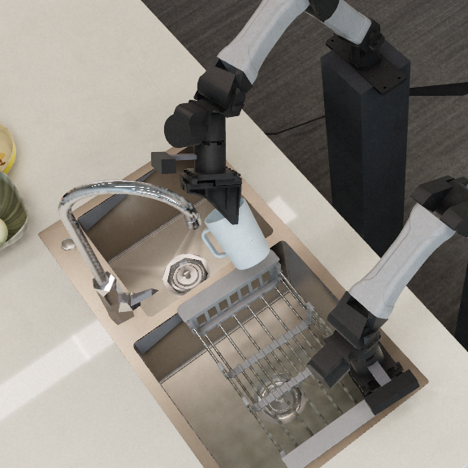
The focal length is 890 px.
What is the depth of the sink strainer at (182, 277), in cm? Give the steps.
Real size ≈ 8.4 cm
Edges: (171, 285), (202, 264)
Apparent size = √((202 − 171)² + (285 − 264)²) = 37 px
Depth = focal length × real size / apparent size = 890 × 8.4 / 37 = 202.1 cm
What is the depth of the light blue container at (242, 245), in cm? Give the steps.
Real size ≈ 10.9 cm
Edges: (209, 249), (258, 225)
Apparent size = √((258 − 209)² + (249 − 225)²) = 55 px
Depth = focal length × real size / apparent size = 890 × 10.9 / 55 = 176.4 cm
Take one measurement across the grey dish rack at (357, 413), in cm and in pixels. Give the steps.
Real size ≈ 39.5 cm
Edges: (222, 277), (339, 441)
Apparent size = √((339 − 222)² + (441 − 277)²) = 201 px
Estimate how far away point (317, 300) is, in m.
1.835
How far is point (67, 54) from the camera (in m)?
2.114
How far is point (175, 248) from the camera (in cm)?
204.0
